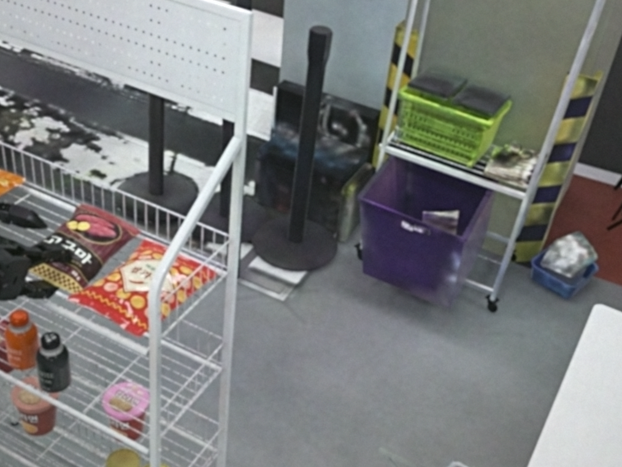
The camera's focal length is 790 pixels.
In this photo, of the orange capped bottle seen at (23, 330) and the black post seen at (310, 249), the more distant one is the black post.
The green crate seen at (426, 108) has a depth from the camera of 2.66 m.
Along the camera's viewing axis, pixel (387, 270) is 2.73 m out.
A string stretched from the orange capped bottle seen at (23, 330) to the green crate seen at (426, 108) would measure 1.56 m.
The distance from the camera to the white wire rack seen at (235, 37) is 1.26 m.
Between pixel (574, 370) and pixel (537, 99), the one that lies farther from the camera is pixel (537, 99).
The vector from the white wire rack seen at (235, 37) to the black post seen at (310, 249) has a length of 1.77 m.
